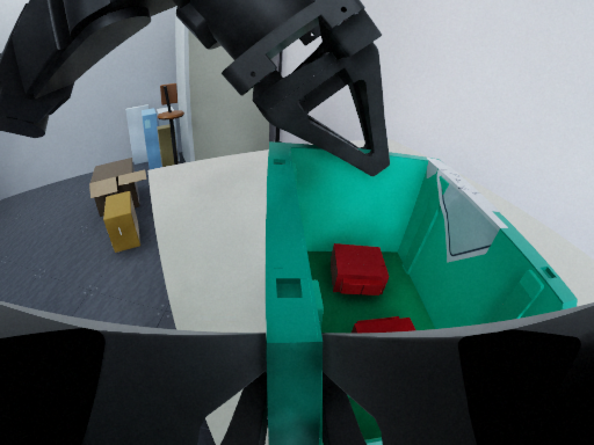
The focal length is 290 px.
Query: What distance separates the yellow box at pixel column 128, row 223 from the spot at pixel column 385, row 279?
Result: 163.5 cm
Query: What distance separates the spot at pixel column 290, row 260 from the red block at pixel column 369, row 267?
Result: 9.9 cm
Query: What distance separates the spot at pixel column 38, row 344 from the spot at pixel column 190, row 231?
Result: 43.0 cm
Query: What distance separates the spot at pixel column 180, row 286 from the spot at pixel column 109, row 28?
Result: 29.2 cm
Query: Does the yellow box at pixel column 128, row 223 or the red block at pixel column 369, row 267 sit farther from the camera?
Result: the yellow box
Query: Please report the distance between the lens and the spot at pixel column 180, row 286.
Result: 33.2 cm
Query: the depth at the spot at pixel column 290, row 260?
Result: 8.4 cm
